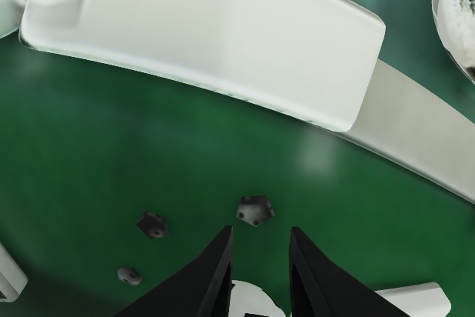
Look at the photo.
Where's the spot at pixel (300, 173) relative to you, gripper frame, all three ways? 0.017 m to the right, 0.017 m up, 0.024 m forward
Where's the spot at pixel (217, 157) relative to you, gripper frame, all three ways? 0.019 m to the left, 0.025 m up, 0.023 m forward
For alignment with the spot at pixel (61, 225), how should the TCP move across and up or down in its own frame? 0.119 m to the left, 0.018 m down
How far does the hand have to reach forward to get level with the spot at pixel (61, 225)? Approx. 0.022 m
